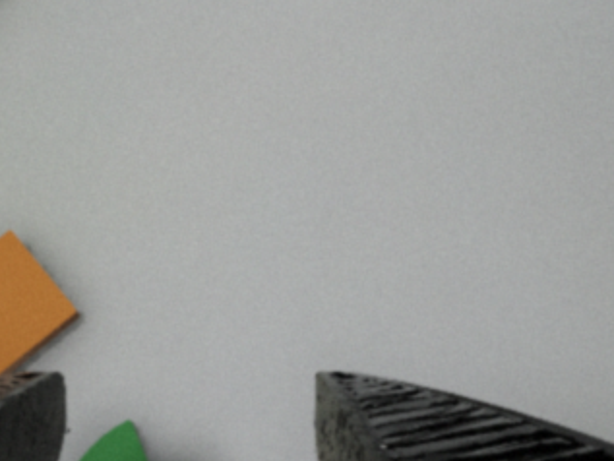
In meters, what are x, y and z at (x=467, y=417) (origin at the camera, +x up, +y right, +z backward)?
(-0.020, 0.018, -0.088)

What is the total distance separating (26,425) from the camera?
9.7 centimetres

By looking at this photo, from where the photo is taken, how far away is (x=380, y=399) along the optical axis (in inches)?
3.73

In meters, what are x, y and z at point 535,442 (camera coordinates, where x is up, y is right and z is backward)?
(-0.021, 0.023, -0.081)

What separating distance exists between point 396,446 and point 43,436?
52 mm

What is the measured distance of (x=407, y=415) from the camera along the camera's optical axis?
0.291 feet

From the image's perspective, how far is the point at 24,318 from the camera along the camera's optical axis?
0.177 m

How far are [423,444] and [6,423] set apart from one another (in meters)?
0.048

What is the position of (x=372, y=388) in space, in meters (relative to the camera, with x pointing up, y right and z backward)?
(-0.020, 0.008, -0.102)

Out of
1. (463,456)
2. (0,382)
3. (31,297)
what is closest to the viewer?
(463,456)

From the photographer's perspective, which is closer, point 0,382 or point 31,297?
point 0,382

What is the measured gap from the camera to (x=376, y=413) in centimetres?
8.9

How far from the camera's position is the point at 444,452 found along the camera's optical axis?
0.078 metres

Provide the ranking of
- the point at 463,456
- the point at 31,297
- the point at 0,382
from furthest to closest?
the point at 31,297 > the point at 0,382 > the point at 463,456

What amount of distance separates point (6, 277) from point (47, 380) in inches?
3.21

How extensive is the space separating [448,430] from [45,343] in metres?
0.122

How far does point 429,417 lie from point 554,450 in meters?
0.014

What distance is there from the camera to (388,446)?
78mm

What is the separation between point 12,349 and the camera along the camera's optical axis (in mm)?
175

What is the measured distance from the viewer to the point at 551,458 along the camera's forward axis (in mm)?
75

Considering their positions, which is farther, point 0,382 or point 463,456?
point 0,382
